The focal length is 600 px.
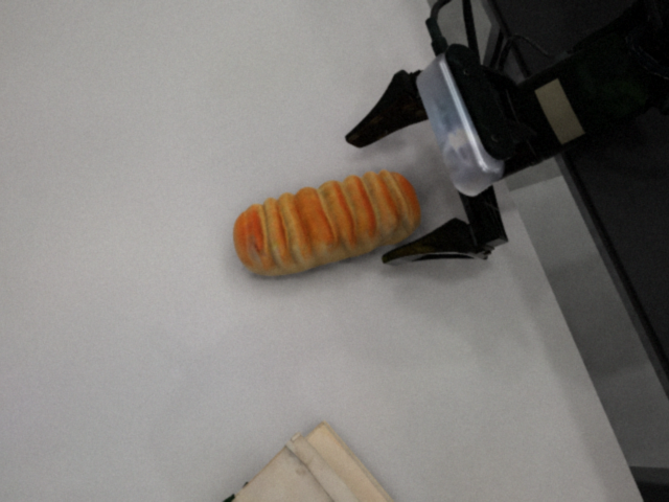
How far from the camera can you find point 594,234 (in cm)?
45.8

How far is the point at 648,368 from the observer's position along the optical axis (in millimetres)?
923

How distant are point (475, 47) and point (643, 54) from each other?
169 mm

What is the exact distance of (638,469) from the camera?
1.944 ft

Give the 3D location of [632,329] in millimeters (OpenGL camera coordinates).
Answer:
(467, -123, -944)

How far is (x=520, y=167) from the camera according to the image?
0.420m

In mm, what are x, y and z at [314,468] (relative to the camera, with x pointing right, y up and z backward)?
(-13, -142, -394)

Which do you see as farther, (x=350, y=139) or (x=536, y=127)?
(x=350, y=139)

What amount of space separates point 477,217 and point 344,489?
0.679 feet

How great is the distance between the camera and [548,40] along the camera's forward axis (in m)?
0.466

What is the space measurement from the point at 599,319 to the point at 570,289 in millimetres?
64

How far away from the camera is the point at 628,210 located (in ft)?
1.367

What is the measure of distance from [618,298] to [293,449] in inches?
29.21

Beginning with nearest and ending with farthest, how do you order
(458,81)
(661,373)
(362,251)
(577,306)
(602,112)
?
(458,81), (602,112), (661,373), (362,251), (577,306)

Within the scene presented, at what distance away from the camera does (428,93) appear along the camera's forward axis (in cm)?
37.3

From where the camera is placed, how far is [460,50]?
37.0cm

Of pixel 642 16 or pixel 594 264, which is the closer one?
pixel 642 16

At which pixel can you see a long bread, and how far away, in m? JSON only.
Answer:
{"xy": [343, 206], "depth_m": 0.474}
